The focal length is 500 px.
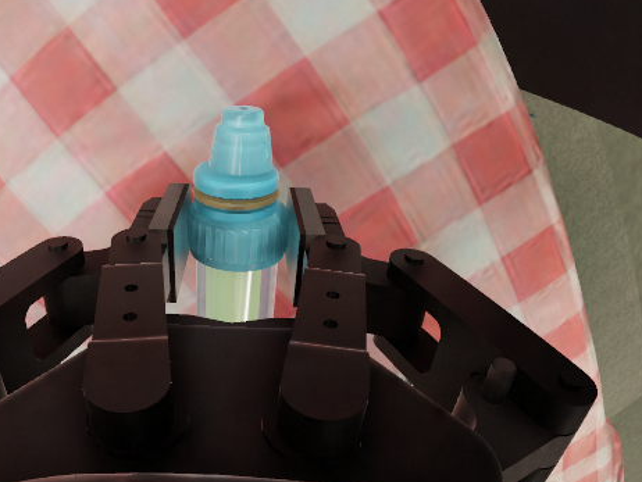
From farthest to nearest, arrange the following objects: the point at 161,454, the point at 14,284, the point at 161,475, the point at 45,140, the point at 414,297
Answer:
the point at 45,140, the point at 414,297, the point at 14,284, the point at 161,454, the point at 161,475

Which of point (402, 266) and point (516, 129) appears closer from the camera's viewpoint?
point (402, 266)

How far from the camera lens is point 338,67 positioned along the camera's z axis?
6.86 inches

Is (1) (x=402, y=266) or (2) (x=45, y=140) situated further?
(2) (x=45, y=140)

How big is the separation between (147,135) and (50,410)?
131mm

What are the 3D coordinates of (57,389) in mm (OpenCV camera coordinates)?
(-40, 23, 66)

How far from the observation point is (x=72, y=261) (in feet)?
0.332

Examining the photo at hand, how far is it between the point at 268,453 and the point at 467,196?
0.165 meters

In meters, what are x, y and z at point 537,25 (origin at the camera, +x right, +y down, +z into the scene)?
(0.156, -0.149, 0.308)

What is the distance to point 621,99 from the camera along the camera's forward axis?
0.261 metres

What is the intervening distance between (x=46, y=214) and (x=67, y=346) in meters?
0.099

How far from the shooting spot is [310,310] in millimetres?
85

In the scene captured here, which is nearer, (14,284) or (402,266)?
(14,284)

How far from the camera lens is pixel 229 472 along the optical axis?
59 millimetres

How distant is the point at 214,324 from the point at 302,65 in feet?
0.377

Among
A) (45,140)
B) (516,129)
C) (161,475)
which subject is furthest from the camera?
(516,129)

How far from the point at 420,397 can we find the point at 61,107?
0.527 feet

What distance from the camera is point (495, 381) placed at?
0.083 m

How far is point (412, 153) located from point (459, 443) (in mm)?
141

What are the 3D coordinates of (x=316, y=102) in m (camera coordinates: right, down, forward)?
(-0.001, -0.051, 0.179)

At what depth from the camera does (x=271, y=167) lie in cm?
14.2

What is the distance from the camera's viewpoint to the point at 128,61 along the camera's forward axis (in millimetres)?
161

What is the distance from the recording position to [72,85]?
0.527ft
